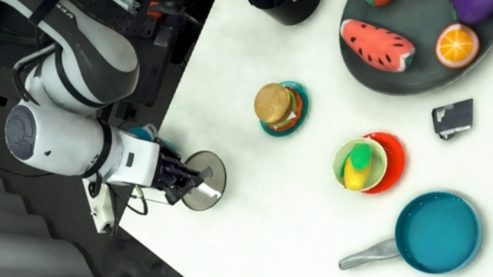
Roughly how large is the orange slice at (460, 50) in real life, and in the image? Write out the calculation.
Physical size ≈ 5.7 cm
Edges: (442, 32), (471, 61)
Size in pixels = √((471 - 442)² + (61 - 32)²) = 41 px
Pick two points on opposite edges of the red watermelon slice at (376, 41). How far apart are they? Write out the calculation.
Physical size ≈ 5.4 cm
Edges: (368, 63), (382, 29)
Size in pixels = √((382 - 368)² + (63 - 29)²) = 37 px
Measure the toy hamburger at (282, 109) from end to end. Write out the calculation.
Physical size ≈ 8.1 cm
Edges: (258, 91), (296, 120)
Size in pixels = √((296 - 258)² + (120 - 91)²) = 48 px
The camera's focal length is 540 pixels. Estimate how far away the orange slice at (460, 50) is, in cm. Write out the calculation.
Depth = focal length · physical size / size in pixels = 540 · 5.7 / 41 = 75.1 cm
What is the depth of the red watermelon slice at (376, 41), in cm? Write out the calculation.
Depth = focal length · physical size / size in pixels = 540 · 5.4 / 37 = 78.8 cm
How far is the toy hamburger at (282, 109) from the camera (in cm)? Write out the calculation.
Depth = focal length · physical size / size in pixels = 540 · 8.1 / 48 = 91.1 cm
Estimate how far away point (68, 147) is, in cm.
71.8
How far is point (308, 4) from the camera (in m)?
0.92
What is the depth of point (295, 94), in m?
0.92
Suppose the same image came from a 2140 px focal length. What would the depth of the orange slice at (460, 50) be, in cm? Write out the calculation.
Depth = focal length · physical size / size in pixels = 2140 · 5.7 / 41 = 297.5 cm
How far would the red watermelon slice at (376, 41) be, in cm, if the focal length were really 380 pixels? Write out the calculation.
Depth = focal length · physical size / size in pixels = 380 · 5.4 / 37 = 55.5 cm
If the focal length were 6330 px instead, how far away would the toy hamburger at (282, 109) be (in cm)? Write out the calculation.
Depth = focal length · physical size / size in pixels = 6330 · 8.1 / 48 = 1068.2 cm
